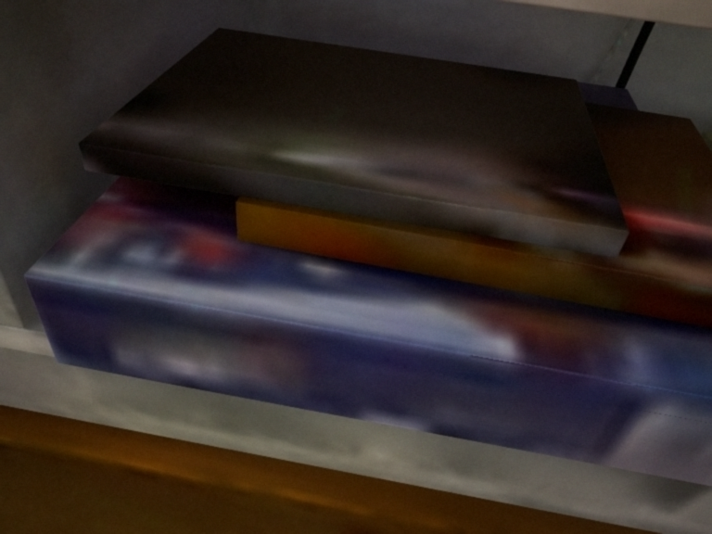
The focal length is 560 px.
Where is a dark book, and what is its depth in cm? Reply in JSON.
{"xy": [394, 150], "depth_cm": 21.8}
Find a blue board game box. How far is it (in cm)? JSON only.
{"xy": [223, 359], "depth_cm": 20.1}
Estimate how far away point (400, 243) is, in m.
0.201
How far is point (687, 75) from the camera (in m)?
0.423
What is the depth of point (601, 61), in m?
0.426
